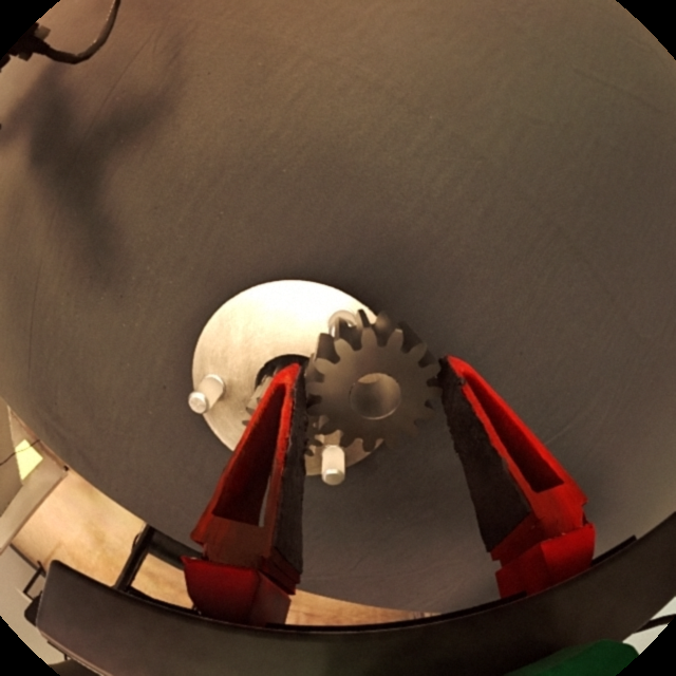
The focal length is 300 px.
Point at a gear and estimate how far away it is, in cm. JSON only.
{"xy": [389, 393], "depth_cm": 9.8}
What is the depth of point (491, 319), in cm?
18.0
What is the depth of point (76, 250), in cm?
16.2
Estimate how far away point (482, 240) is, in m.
0.166
